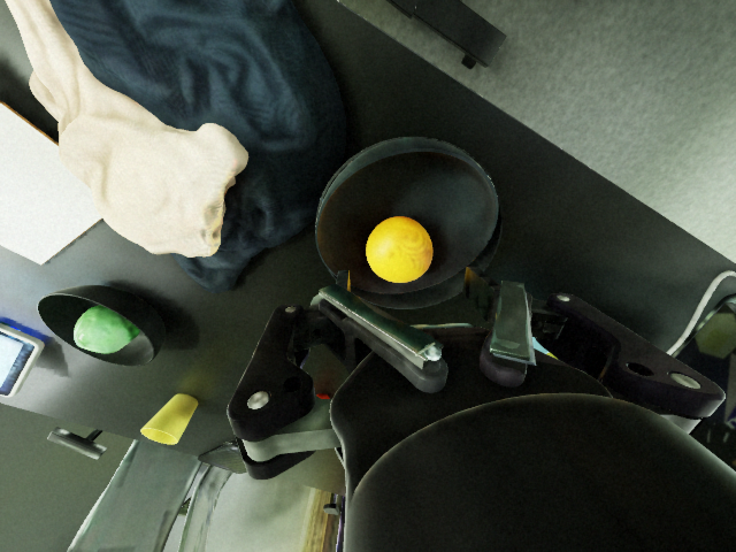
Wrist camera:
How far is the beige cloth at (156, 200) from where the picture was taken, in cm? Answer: Estimated at 18 centimetres.
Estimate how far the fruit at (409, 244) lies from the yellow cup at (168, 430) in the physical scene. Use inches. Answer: About 26 inches.
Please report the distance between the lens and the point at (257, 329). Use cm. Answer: About 40 centimetres from the camera.
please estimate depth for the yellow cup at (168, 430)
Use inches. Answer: Around 20 inches.
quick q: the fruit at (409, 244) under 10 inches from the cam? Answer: Yes
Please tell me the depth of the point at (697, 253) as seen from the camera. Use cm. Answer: It's roughly 26 centimetres from the lens.
